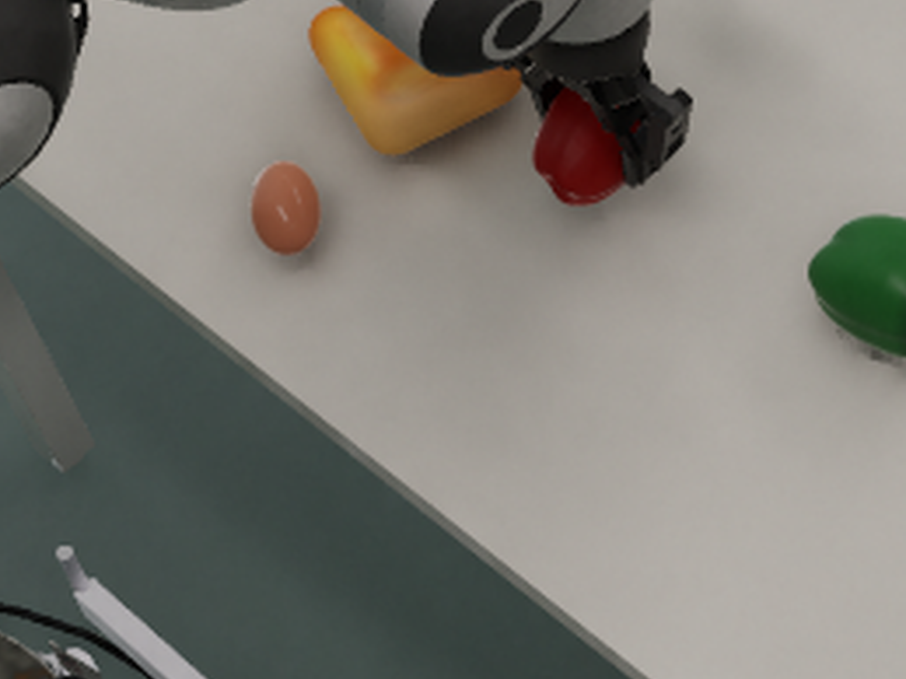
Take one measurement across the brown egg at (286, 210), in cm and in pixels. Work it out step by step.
Physical size ≈ 5.9 cm
Edges: (286, 161), (286, 255)
Size in pixels = 255 - 161 = 94 px
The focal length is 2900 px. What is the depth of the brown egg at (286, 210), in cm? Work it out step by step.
Depth = focal length · physical size / size in pixels = 2900 · 5.9 / 94 = 182.0 cm
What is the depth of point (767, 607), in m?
1.660
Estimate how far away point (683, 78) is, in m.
1.828
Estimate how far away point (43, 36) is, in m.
1.128
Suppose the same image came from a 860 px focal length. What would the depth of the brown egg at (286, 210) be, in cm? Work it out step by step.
Depth = focal length · physical size / size in pixels = 860 · 5.9 / 94 = 54.0 cm
